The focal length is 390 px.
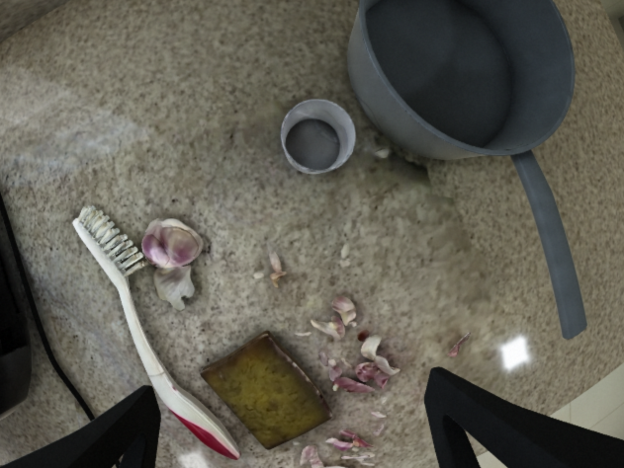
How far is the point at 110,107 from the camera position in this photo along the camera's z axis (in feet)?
0.936

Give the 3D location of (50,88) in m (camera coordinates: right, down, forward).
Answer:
(-0.234, -0.132, 0.278)

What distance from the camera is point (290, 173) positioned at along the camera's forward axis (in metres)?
0.302

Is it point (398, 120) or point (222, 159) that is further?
point (222, 159)

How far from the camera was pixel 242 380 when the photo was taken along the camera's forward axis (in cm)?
29.3

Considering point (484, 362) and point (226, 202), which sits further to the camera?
point (484, 362)

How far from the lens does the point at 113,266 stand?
277 mm

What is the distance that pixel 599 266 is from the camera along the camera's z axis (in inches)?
13.21

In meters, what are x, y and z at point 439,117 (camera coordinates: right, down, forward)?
(0.108, -0.096, 0.306)

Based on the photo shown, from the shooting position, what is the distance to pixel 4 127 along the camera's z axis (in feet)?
0.906

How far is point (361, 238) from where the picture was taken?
311 mm

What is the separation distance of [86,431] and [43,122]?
1.049 feet

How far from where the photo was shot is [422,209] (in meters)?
0.314

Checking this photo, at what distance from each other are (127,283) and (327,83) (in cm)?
22.9

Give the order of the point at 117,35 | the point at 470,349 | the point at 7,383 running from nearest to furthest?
the point at 7,383
the point at 117,35
the point at 470,349

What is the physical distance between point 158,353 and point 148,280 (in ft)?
0.214

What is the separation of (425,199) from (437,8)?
0.175m
